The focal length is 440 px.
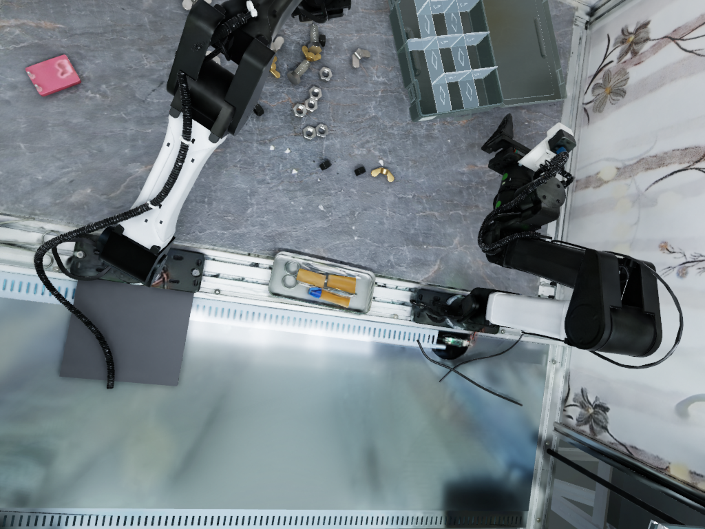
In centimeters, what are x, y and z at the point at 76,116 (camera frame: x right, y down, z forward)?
(-46.6, -25.0, 73.7)

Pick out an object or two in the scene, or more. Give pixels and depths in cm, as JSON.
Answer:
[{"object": "divider plates", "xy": [463, 61], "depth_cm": 90.3}, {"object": "blue capped orange tube", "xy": [345, 302], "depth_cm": 85.4}, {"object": "silver metal tray", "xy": [367, 288], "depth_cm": 87.2}]

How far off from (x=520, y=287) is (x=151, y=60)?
867mm

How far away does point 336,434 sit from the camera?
85.2 centimetres

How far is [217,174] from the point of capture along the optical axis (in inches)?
31.55

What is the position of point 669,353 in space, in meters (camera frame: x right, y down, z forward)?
(0.368, 0.103, 0.507)

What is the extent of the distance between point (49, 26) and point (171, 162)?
0.43 meters

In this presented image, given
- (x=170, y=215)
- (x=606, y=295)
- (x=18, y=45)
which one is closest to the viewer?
(x=606, y=295)

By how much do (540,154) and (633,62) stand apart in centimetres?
44.2

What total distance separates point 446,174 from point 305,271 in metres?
0.37

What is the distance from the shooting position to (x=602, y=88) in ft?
3.43

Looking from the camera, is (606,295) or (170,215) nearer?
(606,295)

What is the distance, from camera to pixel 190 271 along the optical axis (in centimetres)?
75.8

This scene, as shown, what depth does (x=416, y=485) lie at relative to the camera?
0.90m

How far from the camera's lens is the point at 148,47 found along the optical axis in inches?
30.30

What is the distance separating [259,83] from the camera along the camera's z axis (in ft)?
1.62

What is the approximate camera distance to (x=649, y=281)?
54.9 centimetres

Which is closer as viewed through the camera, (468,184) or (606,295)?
(606,295)
